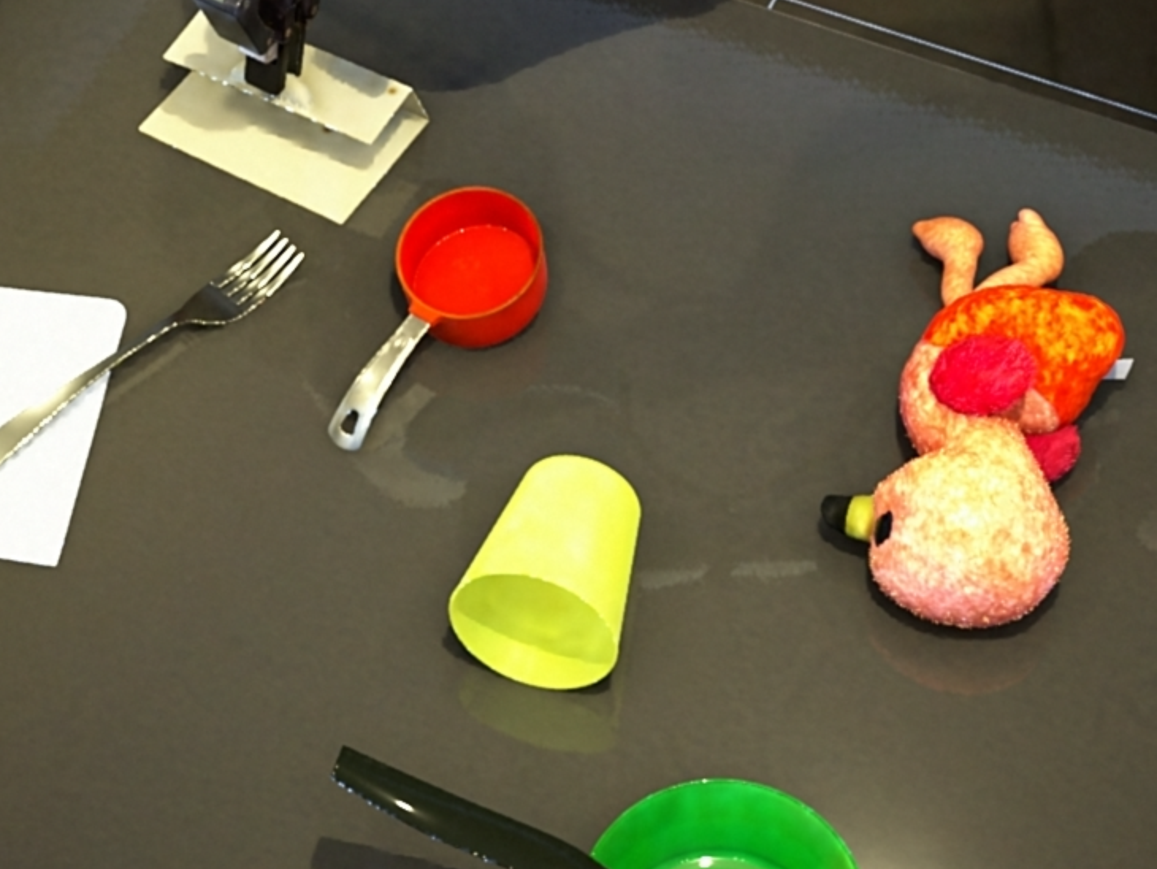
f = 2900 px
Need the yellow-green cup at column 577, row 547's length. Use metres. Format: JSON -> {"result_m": 0.10}
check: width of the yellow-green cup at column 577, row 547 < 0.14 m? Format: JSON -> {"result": true}
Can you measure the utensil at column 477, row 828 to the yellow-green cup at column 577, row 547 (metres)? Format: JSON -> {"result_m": 0.14}
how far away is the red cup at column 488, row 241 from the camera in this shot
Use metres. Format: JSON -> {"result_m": 1.46}
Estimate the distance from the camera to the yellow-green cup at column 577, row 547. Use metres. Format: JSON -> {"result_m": 1.28}
